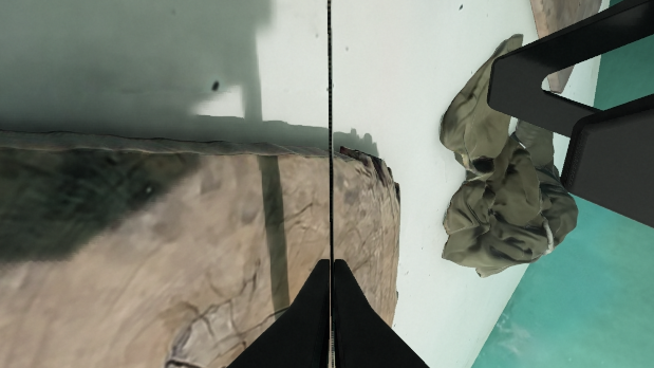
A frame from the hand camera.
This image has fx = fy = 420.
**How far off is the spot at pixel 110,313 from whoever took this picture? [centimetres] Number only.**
15.7

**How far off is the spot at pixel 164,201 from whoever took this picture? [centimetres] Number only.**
15.8

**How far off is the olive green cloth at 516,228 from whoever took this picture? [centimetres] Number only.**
42.9

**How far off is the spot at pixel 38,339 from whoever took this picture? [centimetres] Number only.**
14.1

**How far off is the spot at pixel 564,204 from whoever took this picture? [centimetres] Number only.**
44.8

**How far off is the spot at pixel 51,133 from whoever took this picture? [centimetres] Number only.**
14.6

